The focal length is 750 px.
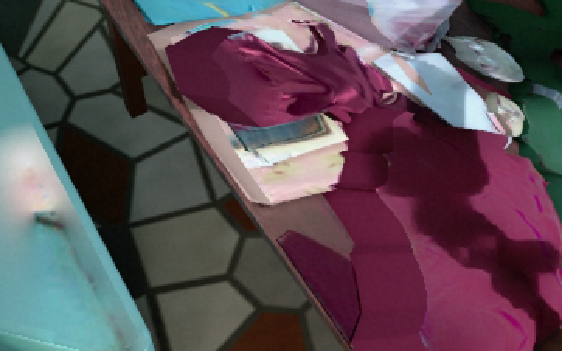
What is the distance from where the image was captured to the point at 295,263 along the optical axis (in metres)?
1.144

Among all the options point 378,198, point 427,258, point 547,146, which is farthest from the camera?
point 547,146

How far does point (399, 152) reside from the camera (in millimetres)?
1213

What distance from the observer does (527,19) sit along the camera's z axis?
146.9 centimetres

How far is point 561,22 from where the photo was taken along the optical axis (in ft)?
4.812

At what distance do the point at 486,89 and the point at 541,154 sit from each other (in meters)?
0.183

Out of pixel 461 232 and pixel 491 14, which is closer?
pixel 461 232

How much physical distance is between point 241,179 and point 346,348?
13.18 inches

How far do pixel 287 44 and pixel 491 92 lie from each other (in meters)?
0.382

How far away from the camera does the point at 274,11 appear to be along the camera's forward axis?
1453mm

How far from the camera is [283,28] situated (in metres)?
1.427

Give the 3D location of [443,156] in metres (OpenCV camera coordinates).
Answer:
(0.262, -0.031, 1.204)

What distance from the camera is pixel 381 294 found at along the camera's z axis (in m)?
1.096

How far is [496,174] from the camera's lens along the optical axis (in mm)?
1209

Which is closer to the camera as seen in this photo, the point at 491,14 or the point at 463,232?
the point at 463,232

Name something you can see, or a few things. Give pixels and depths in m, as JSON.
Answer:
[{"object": "magenta garment", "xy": [482, 271], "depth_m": 1.082}, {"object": "dark maroon fabric scrap", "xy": [317, 257], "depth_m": 1.152}, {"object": "white paper sheet", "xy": [441, 78], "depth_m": 1.365}, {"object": "pale cloth wad", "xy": [488, 66], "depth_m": 1.370}, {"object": "pale pink cloth", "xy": [278, 190], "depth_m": 1.207}]

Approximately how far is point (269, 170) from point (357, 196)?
153mm

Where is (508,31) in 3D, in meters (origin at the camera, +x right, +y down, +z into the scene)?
(0.438, -0.276, 1.446)
